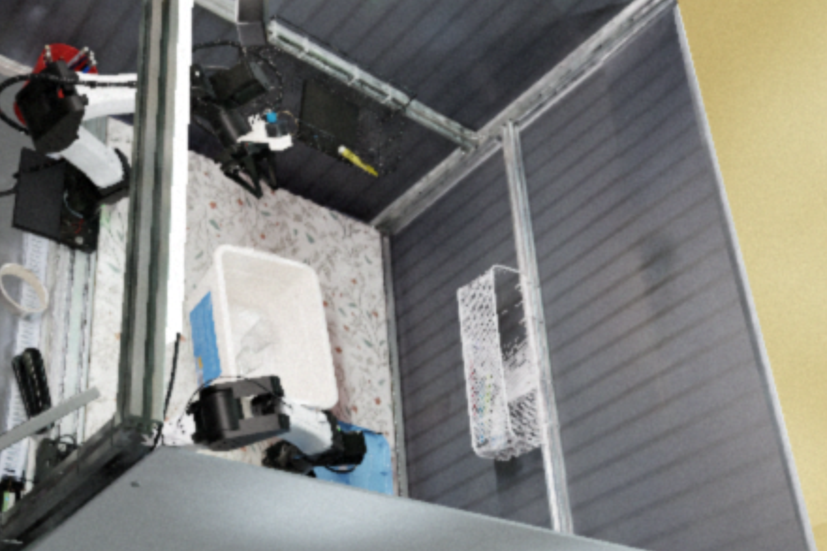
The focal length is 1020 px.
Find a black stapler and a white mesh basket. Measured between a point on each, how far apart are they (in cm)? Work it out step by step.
Black stapler: pixel (40, 401), depth ≈ 173.6 cm
White mesh basket: pixel (483, 350), depth ≈ 203.2 cm
Gap in the image plane ≈ 75.6 cm
Depth gap = 203.2 − 173.6 = 29.6 cm
Straight-line distance = √(gap in the image plane² + depth gap²) = √(75.6² + 29.6²) = 81.2 cm
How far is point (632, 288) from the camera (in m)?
1.940
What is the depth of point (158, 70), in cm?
100.8
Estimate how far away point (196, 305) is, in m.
2.038
